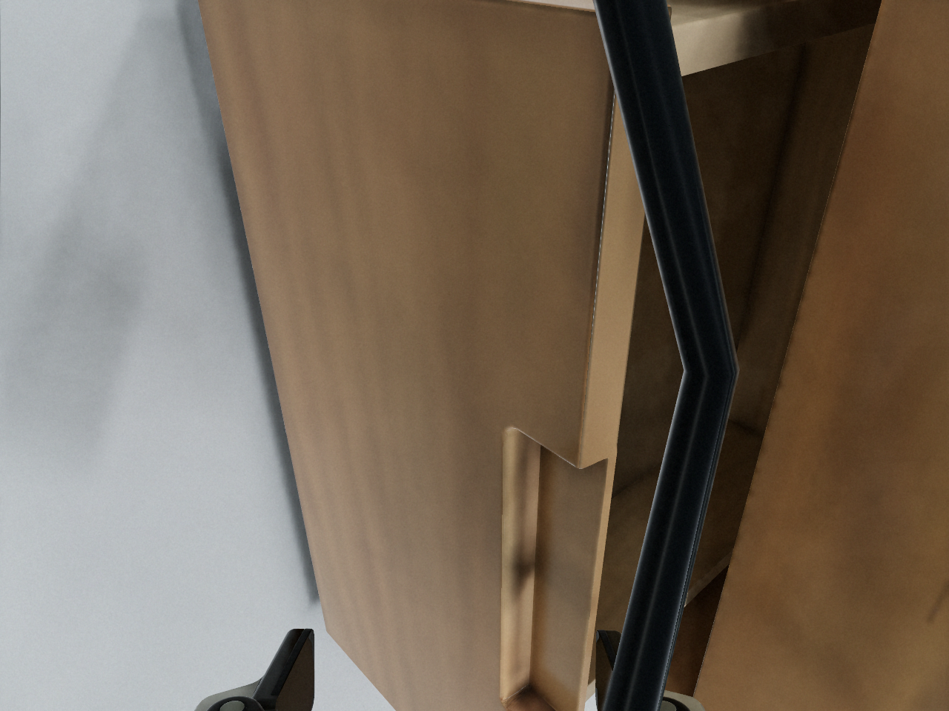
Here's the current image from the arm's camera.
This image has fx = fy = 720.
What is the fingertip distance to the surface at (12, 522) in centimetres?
Estimated at 16.6 centimeters.
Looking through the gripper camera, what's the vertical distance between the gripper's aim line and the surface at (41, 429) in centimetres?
About 5.4 centimeters up.
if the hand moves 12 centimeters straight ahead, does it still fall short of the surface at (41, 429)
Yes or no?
no
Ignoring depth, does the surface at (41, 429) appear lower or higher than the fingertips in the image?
In the image, the surface at (41, 429) appears higher than the fingertips.
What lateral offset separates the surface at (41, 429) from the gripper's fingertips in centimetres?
My estimate is 14.3 centimeters to the left.
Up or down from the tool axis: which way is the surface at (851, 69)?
The gripper should go up.
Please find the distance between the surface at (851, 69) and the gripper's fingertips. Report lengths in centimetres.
Approximately 32.1 centimeters.
